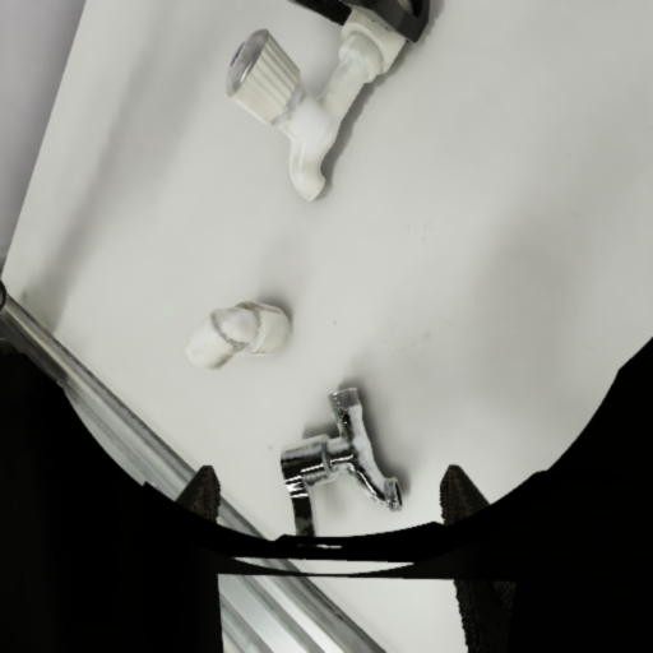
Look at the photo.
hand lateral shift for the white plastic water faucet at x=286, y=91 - 1.0 inches left
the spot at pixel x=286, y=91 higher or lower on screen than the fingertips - higher
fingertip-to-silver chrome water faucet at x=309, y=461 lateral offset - 0.5 inches left
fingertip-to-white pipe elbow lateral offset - 2.0 inches left
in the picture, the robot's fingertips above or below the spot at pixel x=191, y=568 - above
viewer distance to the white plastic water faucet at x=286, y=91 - 7.5 inches
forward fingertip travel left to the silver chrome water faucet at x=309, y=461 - 2.2 inches
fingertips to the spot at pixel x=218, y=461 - 7.6 inches
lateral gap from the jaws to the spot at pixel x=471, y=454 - 3.2 inches right
